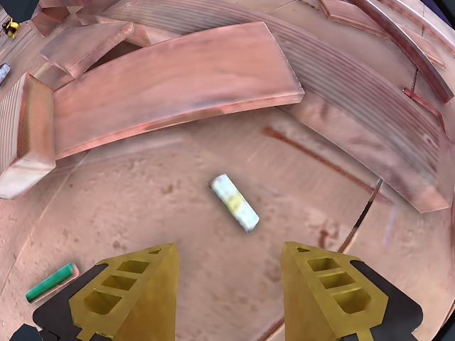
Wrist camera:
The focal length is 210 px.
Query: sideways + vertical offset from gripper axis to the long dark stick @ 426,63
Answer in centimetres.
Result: The in-plane displacement from the gripper axis to the long dark stick @ 426,63 amounts to 25.7 cm to the right and 13.6 cm up.
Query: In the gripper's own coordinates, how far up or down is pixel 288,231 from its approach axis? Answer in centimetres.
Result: The up/down move of the end effector in its own frame that lines it up with pixel 288,231 is 1.6 cm down.
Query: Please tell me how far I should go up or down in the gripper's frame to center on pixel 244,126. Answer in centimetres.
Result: For the arm to point straight at pixel 244,126, its up/down shift in the end effector's frame is 4.0 cm up.
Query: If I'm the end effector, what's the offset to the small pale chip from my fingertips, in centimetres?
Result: 0.5 cm to the left, 1.1 cm up and 4.8 cm forward to get there.
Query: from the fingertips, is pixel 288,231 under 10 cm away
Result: yes
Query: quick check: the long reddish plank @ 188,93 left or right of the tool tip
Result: Left, no doubt.
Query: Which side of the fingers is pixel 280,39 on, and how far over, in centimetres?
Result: 3.7 cm to the right, approximately.
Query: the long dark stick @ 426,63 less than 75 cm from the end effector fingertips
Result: yes
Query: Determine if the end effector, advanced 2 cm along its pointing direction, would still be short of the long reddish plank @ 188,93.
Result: yes
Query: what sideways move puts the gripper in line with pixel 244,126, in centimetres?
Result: Estimate: 1.0 cm to the right.
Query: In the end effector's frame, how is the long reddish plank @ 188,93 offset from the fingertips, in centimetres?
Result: Using the gripper's own axes, the move from the fingertips to the long reddish plank @ 188,93 is 2.4 cm to the left, 6.6 cm up and 4.8 cm forward.
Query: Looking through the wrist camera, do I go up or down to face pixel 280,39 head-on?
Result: The answer is up.
